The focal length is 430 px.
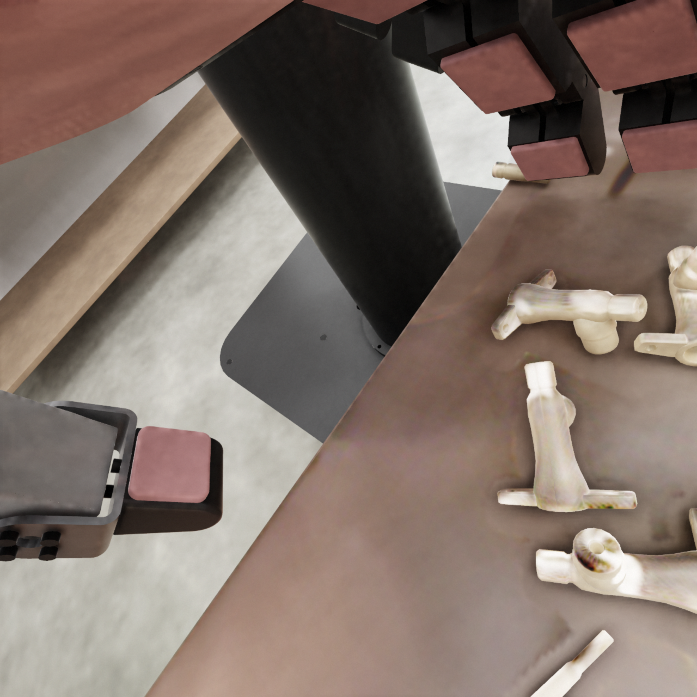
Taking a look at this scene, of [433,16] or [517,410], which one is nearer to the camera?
[433,16]

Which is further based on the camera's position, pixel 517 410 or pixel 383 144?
pixel 383 144

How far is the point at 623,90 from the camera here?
131 mm

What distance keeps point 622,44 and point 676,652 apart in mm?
149

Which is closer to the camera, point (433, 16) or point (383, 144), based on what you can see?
point (433, 16)

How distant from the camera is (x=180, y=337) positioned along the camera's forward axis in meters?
1.559

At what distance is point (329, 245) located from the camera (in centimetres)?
47.5

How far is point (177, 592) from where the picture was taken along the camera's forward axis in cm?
106.9

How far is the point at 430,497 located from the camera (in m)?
0.146

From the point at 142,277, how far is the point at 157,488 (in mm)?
1979

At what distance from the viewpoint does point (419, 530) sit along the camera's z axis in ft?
0.466

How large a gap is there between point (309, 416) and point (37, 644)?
1.150 meters

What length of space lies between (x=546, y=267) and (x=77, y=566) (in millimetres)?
1525

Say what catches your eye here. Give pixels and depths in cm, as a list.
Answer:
- pipe fitting (587, 567): 10.2 cm
- off-white metal fitting (563, 475): 11.9 cm

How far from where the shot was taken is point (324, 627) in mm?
139

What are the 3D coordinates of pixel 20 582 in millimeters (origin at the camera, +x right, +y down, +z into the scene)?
(-993, 709, 1295)

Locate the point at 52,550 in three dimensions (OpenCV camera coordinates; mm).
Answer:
(-73, 50, 105)

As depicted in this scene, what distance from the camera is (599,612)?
11.4 cm
